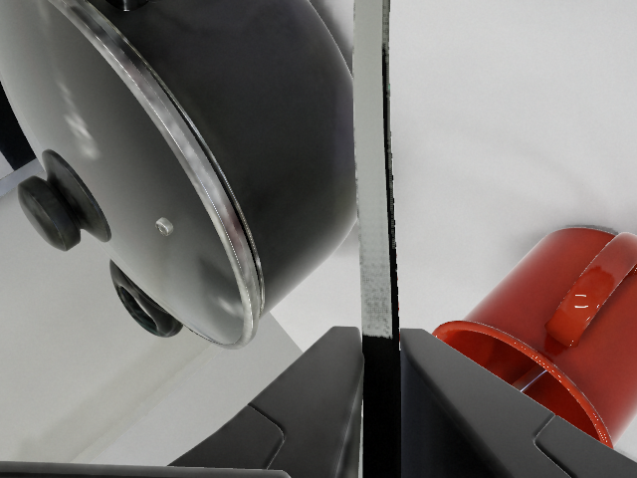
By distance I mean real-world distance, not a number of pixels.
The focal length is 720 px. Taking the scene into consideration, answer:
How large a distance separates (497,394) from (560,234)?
27.1cm

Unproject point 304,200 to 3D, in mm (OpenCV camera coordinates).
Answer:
(-7, -19, 362)

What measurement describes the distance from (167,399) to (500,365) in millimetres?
848

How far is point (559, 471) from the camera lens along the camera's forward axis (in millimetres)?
61

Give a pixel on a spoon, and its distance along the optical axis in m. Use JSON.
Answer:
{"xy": [383, 295], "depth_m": 0.085}

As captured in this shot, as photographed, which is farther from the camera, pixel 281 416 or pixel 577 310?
pixel 577 310

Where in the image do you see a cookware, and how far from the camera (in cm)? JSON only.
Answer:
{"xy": [197, 270], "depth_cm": 35.7}

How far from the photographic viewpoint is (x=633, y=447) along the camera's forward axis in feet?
1.339

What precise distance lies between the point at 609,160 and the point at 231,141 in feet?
0.533

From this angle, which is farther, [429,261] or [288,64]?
[429,261]

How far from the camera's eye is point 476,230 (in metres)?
0.393

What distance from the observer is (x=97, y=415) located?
1.266 meters

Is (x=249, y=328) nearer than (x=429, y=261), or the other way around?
(x=249, y=328)

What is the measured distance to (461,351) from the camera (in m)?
0.344

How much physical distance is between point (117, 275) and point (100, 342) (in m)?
0.762

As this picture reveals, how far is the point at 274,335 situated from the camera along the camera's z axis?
1.222 m

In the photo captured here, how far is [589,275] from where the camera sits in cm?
27.1

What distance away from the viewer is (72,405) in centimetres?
124.2

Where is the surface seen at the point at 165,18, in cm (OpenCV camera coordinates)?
(-6.9, -9.9, 32.3)
